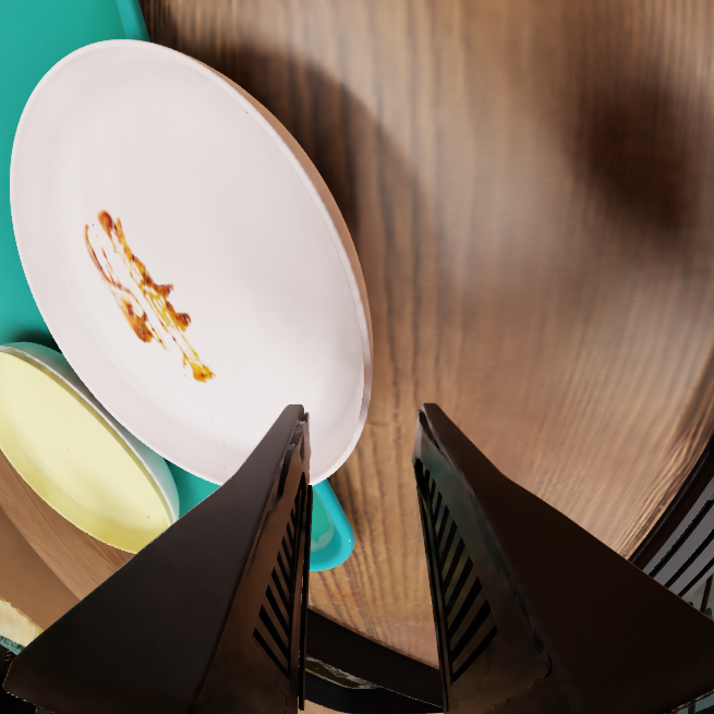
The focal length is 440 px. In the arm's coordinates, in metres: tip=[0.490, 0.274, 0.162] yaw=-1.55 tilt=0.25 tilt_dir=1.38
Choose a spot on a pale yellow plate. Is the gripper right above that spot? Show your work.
Pale yellow plate: pixel (107, 491)
Where the gripper would land: (404, 295)
Gap right in the image ≈ -0.209 m
Gap up in the image ≈ -0.172 m
Image right, in the arm's axes = (cos(yaw), sin(yaw)) = (cos(-1.55), sin(-1.55)) = (0.021, -1.000)
Image up, in the arm's axes = (-sin(yaw), cos(yaw)) = (1.000, 0.021)
Move = gap right · image right + gap up · image up = -0.209 · (0.021, -1.000) + (-0.172) · (1.000, 0.021) = (-0.176, 0.205) m
Target = tip + move = (0.490, 0.274) + (-0.176, 0.205) = (0.314, 0.479) m
Distance to move = √((-0.176)² + 0.205²) = 0.270 m
Lined up (within 0.02 m)? 0.270 ≥ 0.02, so no
